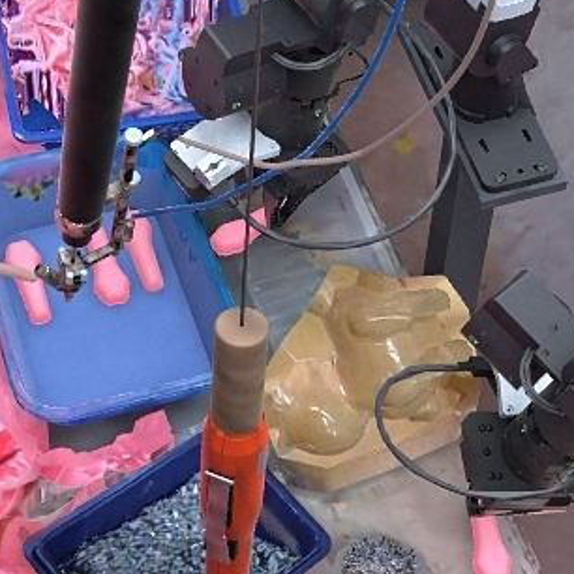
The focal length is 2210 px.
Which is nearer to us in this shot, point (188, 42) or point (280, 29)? Point (280, 29).
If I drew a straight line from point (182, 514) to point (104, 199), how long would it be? Approximately 30 centimeters.
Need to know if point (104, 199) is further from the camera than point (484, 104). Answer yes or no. No.
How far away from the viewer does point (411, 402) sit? Approximately 175 centimeters.
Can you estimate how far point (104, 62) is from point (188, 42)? Approximately 59 centimeters.
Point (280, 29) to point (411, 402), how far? Approximately 31 centimeters.
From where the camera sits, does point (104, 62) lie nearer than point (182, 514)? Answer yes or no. Yes.
